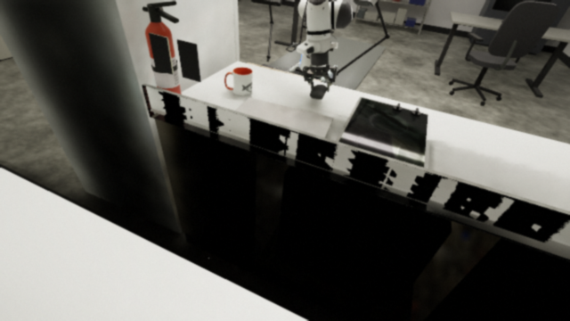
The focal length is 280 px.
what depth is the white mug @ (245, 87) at 1173 millimeters
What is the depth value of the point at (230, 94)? 1206 millimeters
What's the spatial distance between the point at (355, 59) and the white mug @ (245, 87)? 701 millimeters
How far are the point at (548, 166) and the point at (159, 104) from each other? 1400 millimeters
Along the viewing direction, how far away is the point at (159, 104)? 1028 millimeters
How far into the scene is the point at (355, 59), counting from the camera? 1525 millimeters
